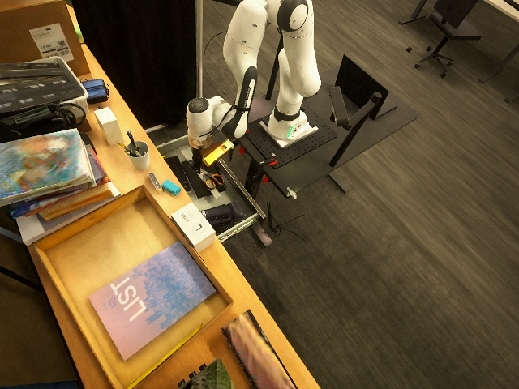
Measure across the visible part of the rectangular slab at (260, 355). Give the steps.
Actual size ~ 8.7 cm
Edges: (243, 366), (271, 349)
Size in the image = sqrt((271 - 243)**2 + (366 - 349)**2) = 33 px
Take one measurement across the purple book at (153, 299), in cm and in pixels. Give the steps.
Actual size ~ 21.2 cm
Edges: (134, 267), (170, 326)
Size in the image = sqrt((170 - 134)**2 + (326 - 267)**2) = 69 px
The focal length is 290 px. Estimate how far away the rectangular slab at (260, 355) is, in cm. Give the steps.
Depth = focal length * actual size / size in the image = 290 * 8.7 / 33 = 76.5 cm
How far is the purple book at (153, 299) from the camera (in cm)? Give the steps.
Depth = focal length * actual size / size in the image = 290 * 21.2 / 69 = 89.1 cm
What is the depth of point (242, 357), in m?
0.776
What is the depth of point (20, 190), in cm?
72.8
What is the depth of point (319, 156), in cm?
149.4
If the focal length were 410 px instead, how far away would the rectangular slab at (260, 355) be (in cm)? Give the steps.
Depth = focal length * actual size / size in the image = 410 * 8.7 / 33 = 108.1 cm
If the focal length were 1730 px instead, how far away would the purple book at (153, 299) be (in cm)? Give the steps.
Depth = focal length * actual size / size in the image = 1730 * 21.2 / 69 = 531.5 cm
